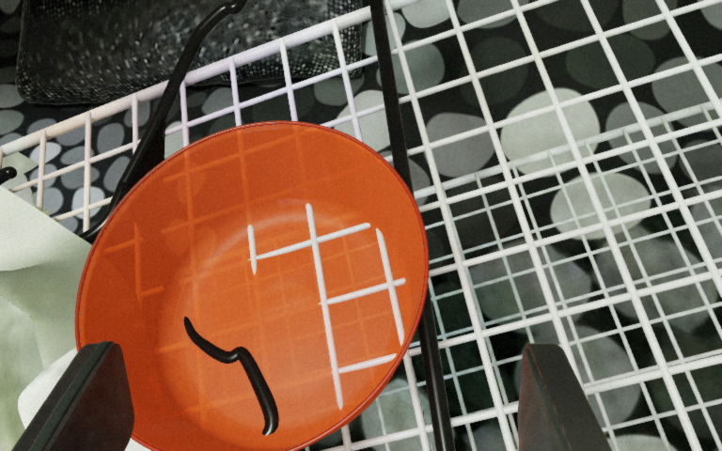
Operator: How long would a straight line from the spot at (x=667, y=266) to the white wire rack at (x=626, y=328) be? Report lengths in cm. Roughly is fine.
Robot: 18 cm
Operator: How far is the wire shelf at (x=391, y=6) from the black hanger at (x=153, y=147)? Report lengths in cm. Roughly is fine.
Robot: 13 cm
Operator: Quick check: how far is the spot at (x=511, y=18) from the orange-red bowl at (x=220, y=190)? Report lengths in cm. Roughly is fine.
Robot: 53 cm
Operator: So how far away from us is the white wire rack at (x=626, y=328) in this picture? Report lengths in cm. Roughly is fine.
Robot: 38 cm
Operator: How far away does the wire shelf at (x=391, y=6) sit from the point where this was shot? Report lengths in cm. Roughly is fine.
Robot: 29 cm
